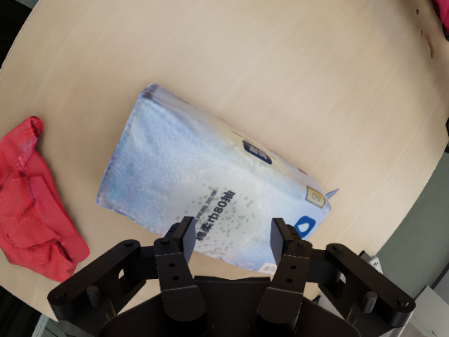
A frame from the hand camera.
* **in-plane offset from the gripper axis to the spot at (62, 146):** 0.194 m to the left, then 0.059 m up
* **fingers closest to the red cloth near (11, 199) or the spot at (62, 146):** The spot at (62, 146)
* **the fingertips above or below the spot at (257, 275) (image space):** Above
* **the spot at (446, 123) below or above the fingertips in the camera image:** Above
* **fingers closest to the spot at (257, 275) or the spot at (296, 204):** The spot at (296, 204)
